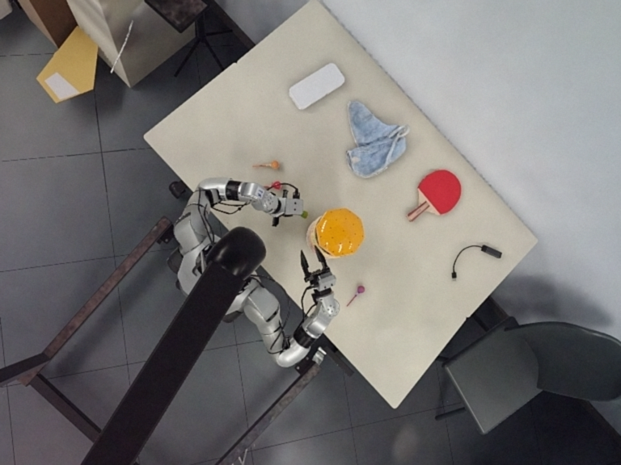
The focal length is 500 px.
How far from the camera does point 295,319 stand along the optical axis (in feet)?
8.020

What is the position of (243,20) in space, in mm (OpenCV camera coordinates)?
(-322, -1023, 2386)

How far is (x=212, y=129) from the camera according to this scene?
1.656 m

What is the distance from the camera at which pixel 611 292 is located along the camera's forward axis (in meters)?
1.795

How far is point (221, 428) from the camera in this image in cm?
231.5

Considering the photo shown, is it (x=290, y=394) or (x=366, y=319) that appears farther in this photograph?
(x=290, y=394)

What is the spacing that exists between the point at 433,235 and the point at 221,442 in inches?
54.99

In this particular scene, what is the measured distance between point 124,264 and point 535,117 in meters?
1.715

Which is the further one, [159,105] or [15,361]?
[159,105]

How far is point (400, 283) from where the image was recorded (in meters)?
1.733

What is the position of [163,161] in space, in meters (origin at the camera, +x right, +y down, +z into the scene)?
(-0.711, -0.343, 2.397)

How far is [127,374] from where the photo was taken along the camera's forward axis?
2.256 meters

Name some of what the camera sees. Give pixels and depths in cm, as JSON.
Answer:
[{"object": "light blue cloth", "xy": [385, 144], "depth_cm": 173.2}, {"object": "red table tennis paddle", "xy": [445, 187], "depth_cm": 179.8}]

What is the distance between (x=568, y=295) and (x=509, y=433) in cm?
99.2

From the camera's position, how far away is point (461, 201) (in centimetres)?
181.9

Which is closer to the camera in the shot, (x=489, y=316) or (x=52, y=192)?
(x=52, y=192)

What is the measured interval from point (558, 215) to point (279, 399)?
1.409m

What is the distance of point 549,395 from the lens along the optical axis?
2.685 m
